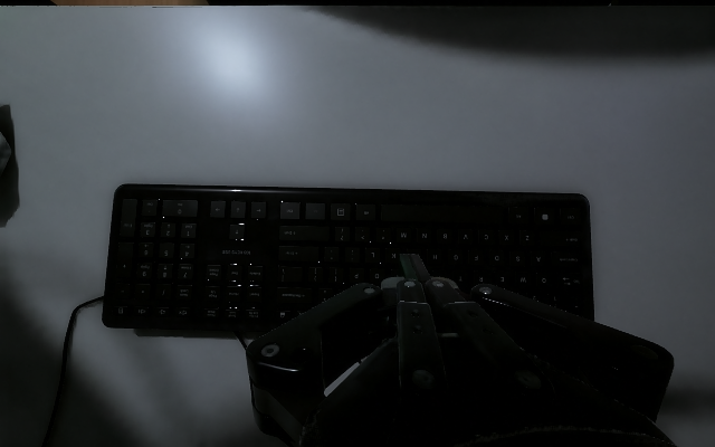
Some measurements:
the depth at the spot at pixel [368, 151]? 28.3 centimeters
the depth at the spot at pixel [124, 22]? 28.8 centimeters
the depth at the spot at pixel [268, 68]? 28.5 centimeters
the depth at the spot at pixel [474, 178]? 28.2 centimeters
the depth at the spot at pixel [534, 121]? 28.0 centimeters
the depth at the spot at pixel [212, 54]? 28.6 centimeters
